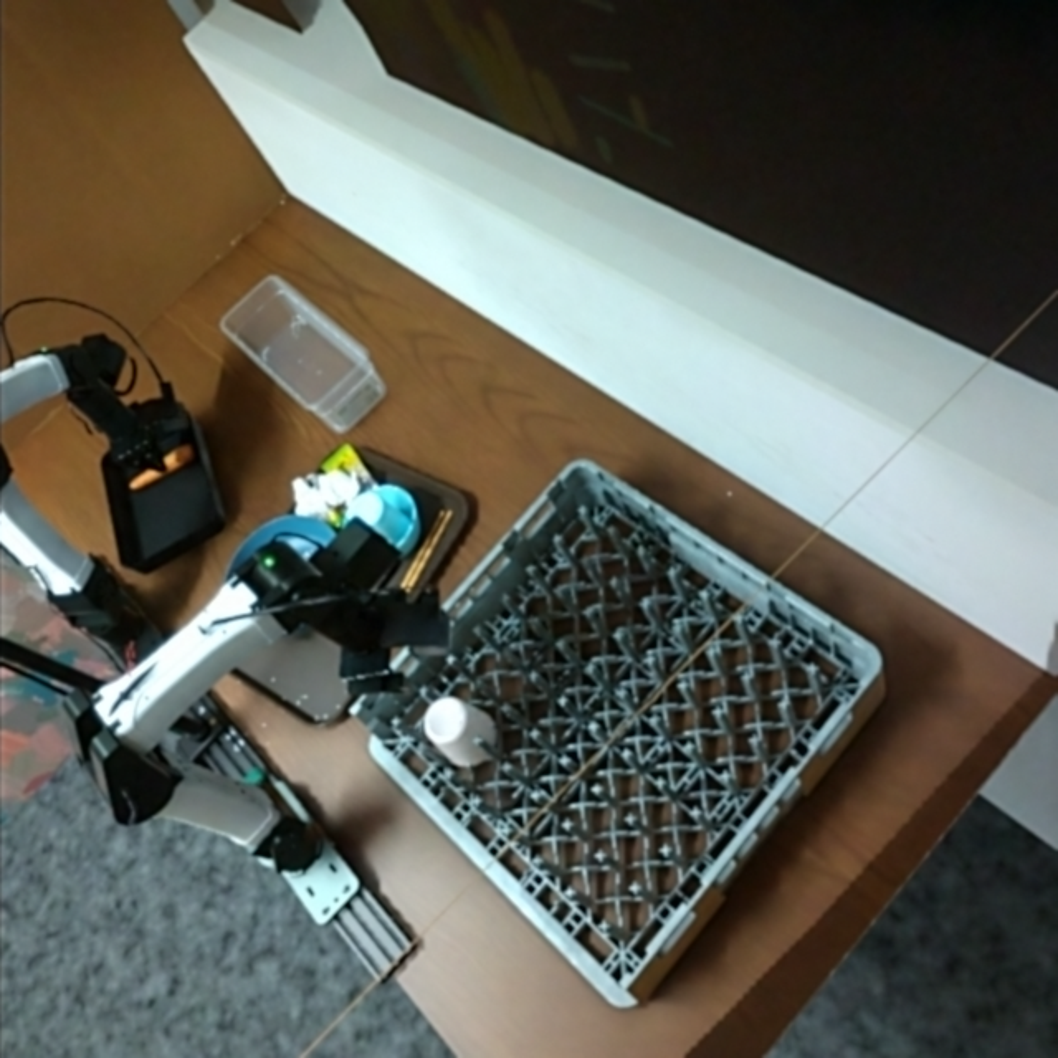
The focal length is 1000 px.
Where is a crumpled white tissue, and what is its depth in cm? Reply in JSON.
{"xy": [341, 485], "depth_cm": 157.1}
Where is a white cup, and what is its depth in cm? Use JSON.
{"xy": [455, 718], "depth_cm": 125.6}
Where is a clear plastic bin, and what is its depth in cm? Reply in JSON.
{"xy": [338, 366], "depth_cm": 174.6}
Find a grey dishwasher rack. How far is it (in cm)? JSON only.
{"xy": [729, 572], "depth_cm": 127.5}
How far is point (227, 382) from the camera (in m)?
1.82
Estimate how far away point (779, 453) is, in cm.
123.0
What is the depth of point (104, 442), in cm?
185.7
